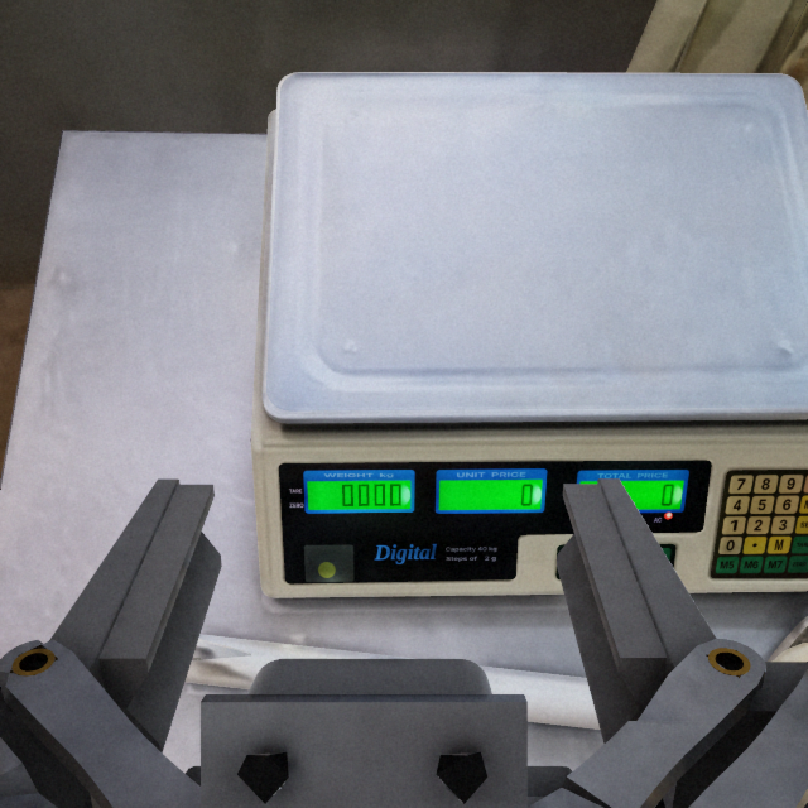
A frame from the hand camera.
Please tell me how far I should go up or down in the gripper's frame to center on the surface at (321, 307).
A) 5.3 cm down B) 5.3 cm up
A
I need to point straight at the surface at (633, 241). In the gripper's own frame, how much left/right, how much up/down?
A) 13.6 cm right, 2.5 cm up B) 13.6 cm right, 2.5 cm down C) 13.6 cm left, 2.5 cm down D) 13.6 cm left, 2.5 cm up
B
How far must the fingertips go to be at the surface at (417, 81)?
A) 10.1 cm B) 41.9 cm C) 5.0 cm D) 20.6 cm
B
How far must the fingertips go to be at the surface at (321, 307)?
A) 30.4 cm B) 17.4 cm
A
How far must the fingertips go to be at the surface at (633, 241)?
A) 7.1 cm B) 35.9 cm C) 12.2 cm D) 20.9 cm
B
